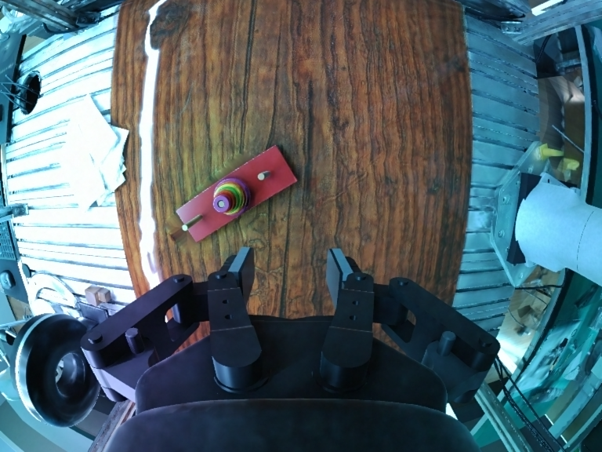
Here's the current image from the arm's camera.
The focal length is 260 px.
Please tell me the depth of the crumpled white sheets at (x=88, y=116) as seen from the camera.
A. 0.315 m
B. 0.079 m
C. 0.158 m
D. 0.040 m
A. 0.315 m
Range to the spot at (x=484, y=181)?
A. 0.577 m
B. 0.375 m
B. 0.375 m
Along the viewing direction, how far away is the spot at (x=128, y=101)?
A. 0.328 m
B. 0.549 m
A. 0.328 m
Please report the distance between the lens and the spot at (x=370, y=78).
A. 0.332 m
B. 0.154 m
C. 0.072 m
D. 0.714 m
A. 0.332 m
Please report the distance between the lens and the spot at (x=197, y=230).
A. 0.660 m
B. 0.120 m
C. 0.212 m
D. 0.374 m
D. 0.374 m
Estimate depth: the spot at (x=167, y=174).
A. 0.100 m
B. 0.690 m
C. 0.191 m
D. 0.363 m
D. 0.363 m
